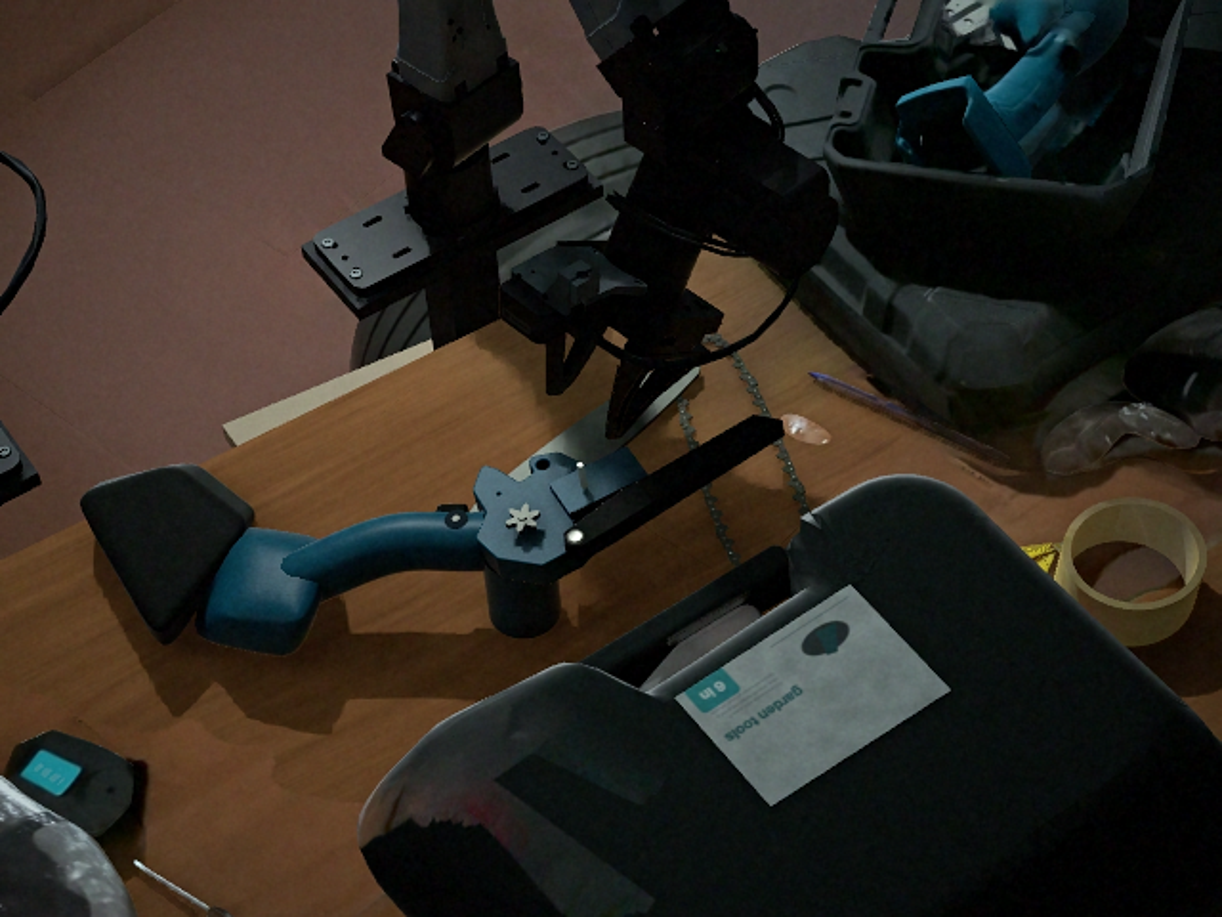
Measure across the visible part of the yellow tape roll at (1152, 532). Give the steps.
Physical size ≈ 8.9 cm
Opposite edges: (1082, 512), (1189, 613)
Size in the image = √((1189 - 1082)² + (613 - 512)²) = 147 px
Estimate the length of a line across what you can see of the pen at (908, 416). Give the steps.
Physical size ≈ 15.2 cm
Opposite edges: (807, 371), (1009, 461)
Size in the image = √((1009 - 807)² + (461 - 371)²) = 221 px
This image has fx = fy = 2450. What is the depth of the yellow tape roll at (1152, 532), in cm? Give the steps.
Depth = focal length × physical size / size in the image = 2450 × 8.9 / 147 = 148.3 cm
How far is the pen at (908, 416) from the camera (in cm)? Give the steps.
Depth = focal length × physical size / size in the image = 2450 × 15.2 / 221 = 168.5 cm
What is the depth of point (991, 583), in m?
1.352
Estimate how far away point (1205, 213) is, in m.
1.642
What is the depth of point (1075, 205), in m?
1.570
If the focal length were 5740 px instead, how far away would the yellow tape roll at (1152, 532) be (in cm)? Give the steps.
Depth = focal length × physical size / size in the image = 5740 × 8.9 / 147 = 347.5 cm
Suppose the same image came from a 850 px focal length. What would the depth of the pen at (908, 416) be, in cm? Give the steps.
Depth = focal length × physical size / size in the image = 850 × 15.2 / 221 = 58.5 cm
